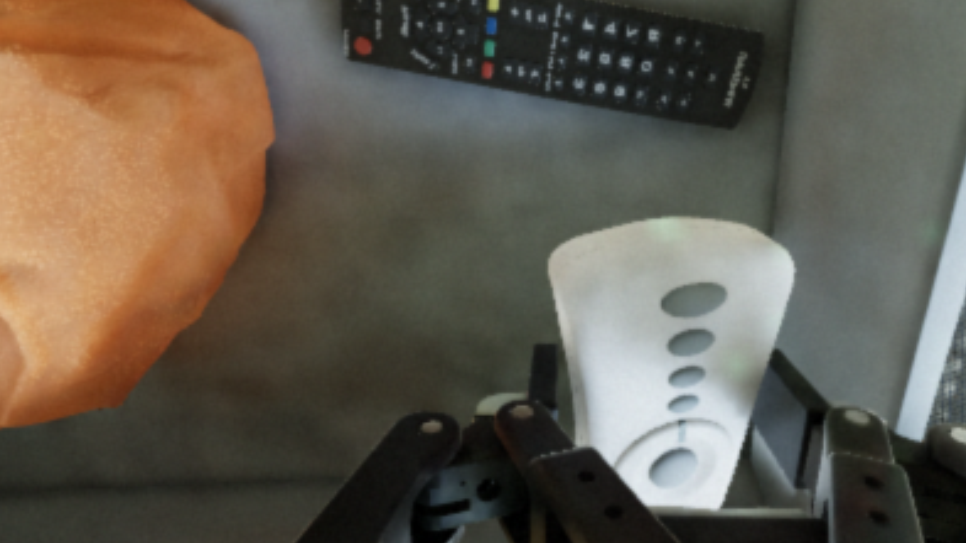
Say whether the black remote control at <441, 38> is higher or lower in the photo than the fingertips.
higher
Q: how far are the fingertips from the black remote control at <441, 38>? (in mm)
202
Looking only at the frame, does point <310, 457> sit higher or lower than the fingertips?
lower
